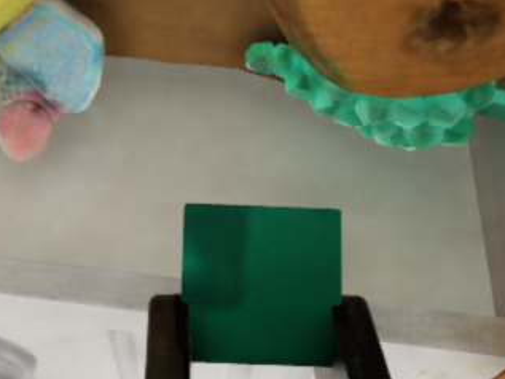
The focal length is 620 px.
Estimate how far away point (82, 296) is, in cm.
17.0
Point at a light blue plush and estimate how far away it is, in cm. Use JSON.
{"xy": [45, 69], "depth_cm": 18.0}
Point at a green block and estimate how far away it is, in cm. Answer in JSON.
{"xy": [265, 273], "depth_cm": 11.2}
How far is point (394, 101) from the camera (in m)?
0.177
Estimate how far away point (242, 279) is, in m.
0.112
